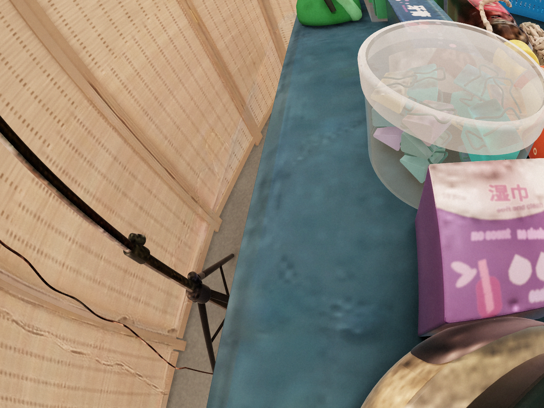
Work out which of the stand located at (35, 166) and pixel (520, 253) is closer to the camera.
pixel (520, 253)
Work out which of pixel (75, 271) and pixel (214, 76) is closer to the camera.
pixel (75, 271)
Work out which of pixel (281, 106) and pixel (174, 248) is closer to the camera.
pixel (281, 106)
Work out which of pixel (453, 355) and pixel (26, 381) is closer to the camera.
pixel (453, 355)
Using depth, how far is pixel (214, 76) from the stand located at (35, 166)?
about 92.7 cm
From pixel (281, 106), how far is pixel (174, 248)?
about 80.9 cm
If you stretched a string from pixel (75, 271) straight to pixel (520, 253), how long would it be?
about 76.3 cm
Distance, pixel (453, 355) to pixel (26, 381)?
about 76.7 cm
